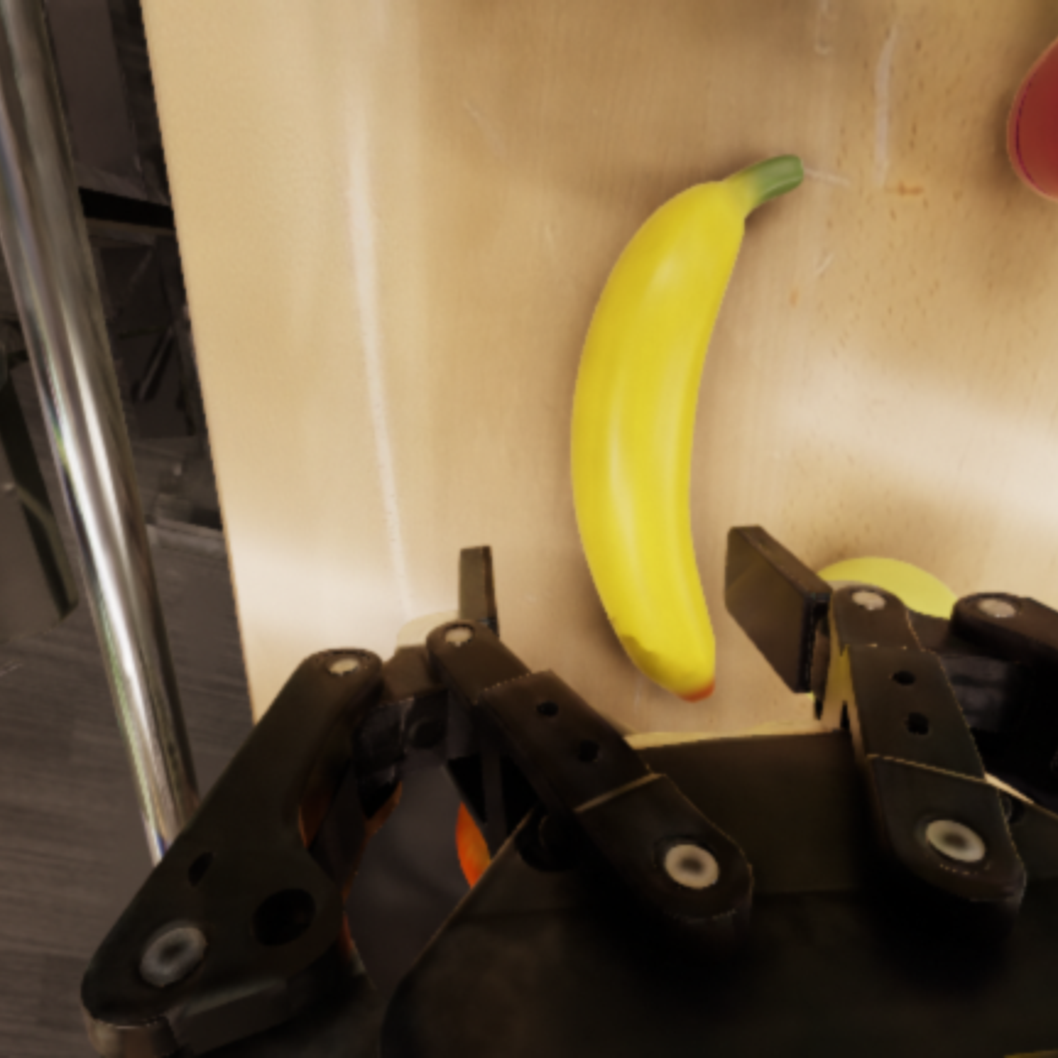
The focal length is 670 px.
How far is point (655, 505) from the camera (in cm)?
20.1
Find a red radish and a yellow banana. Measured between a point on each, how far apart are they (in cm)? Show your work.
Red radish: pixel (1042, 135), depth ≈ 18.1 cm
Yellow banana: pixel (647, 319), depth ≈ 18.3 cm
Difference in the image plane ≈ 11.7 cm
Depth difference = 18.3 - 18.1 = 0.2 cm
Total distance = sqrt(difference in the image plane^2 + depth difference^2) = sqrt(11.7^2 + 0.2^2) = 11.7 cm
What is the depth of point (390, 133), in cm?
19.4
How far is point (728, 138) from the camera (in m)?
0.201
